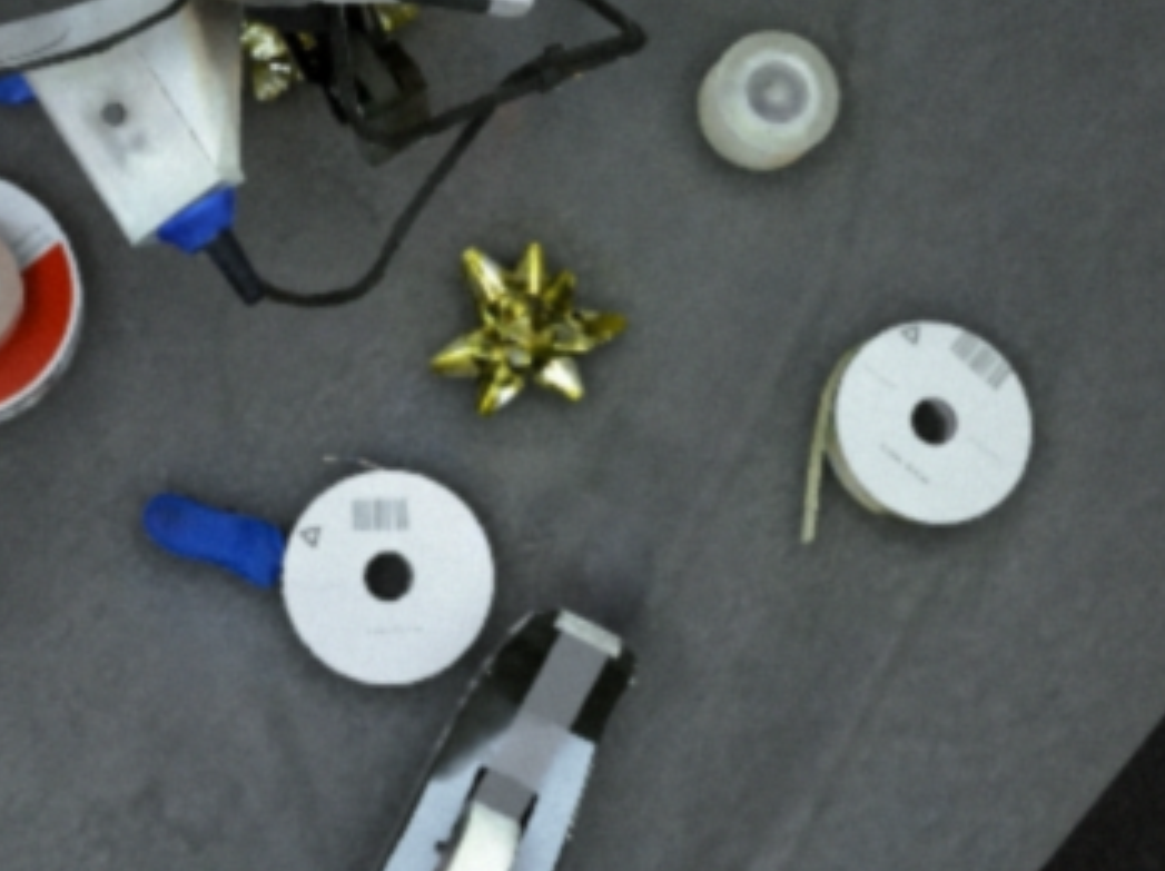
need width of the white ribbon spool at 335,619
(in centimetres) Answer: 8.2
